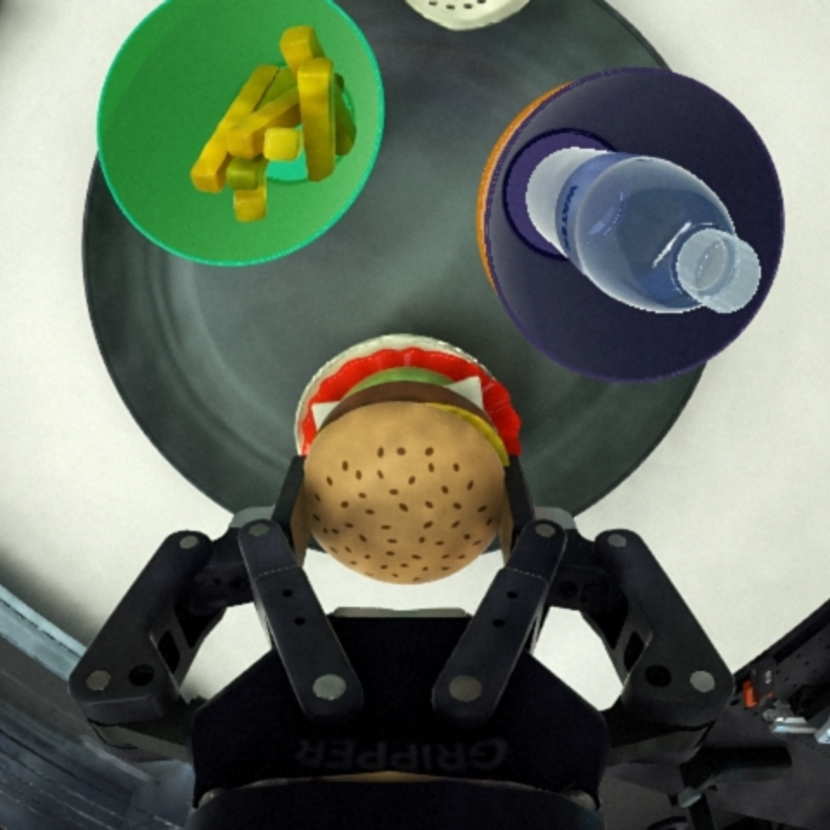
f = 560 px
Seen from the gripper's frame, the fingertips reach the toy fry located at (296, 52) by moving 0.03 m to the left, 0.14 m up and 0.01 m forward.
